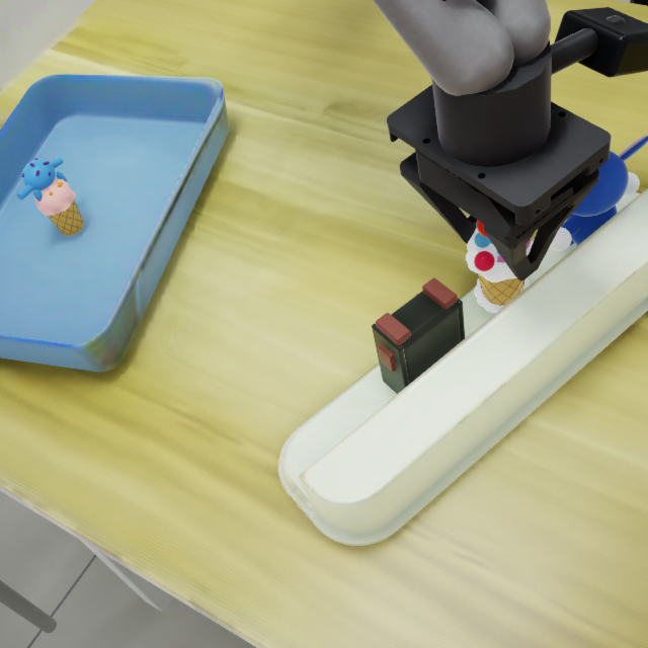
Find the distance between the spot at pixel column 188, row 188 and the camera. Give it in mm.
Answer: About 655 mm
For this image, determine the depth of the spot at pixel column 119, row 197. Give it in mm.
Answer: About 695 mm
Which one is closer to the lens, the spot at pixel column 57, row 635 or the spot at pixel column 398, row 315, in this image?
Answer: The spot at pixel column 398, row 315
